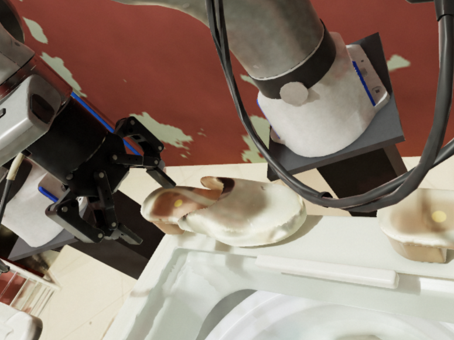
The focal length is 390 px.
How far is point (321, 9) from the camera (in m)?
1.170
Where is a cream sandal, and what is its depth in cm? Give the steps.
Position in the image: (218, 207)
Opposite edges: (219, 241), (229, 177)
Apparent size = √((229 - 219)² + (241 - 177)²) = 65 px
Actual size ≈ 8.8 cm
Depth = focal length × actual size / apparent size = 390 × 8.8 / 65 = 52.8 cm
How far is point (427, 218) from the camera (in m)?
0.386
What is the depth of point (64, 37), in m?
1.669
